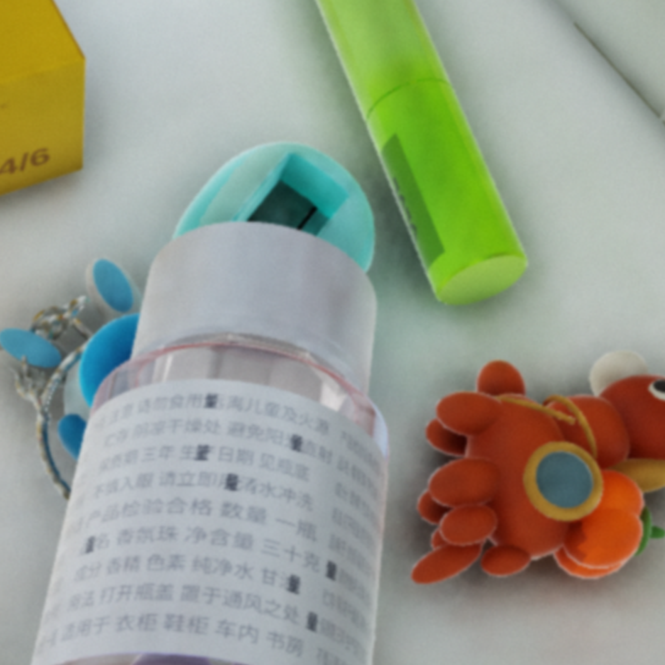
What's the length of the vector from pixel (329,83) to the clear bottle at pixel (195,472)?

It comes to 0.118 m.

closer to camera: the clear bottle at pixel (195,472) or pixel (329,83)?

I'd say the clear bottle at pixel (195,472).

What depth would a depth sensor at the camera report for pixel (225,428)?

Pixel (225,428) sits about 0.151 m away.

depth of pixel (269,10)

Roughly 0.253 m from the viewpoint.

